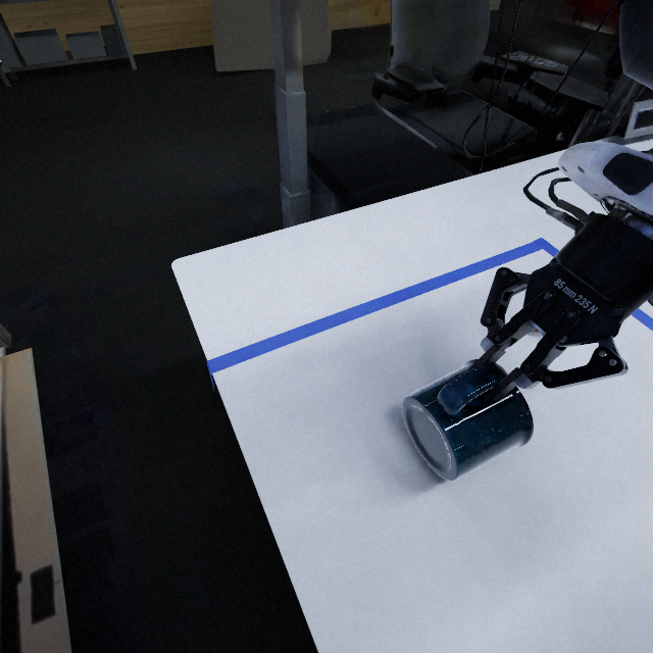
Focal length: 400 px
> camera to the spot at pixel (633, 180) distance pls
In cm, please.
27.7 centimeters
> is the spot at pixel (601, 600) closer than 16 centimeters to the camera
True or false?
false
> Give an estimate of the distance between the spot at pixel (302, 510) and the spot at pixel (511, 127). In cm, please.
170.9 centimeters
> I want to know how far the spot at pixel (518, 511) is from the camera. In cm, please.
42.3 centimeters
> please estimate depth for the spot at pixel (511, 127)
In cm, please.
158.5 centimeters
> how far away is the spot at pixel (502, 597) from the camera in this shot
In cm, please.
37.3 centimeters
